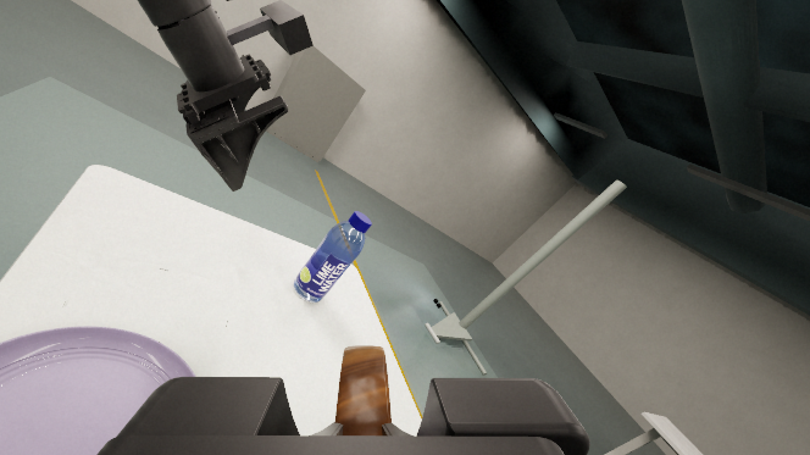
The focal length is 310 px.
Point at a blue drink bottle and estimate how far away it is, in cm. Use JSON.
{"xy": [344, 234], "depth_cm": 57.3}
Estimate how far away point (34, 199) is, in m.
1.344
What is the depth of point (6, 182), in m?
1.322
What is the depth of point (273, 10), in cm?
32.0
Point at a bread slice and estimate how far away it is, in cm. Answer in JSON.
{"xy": [367, 404], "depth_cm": 13.6}
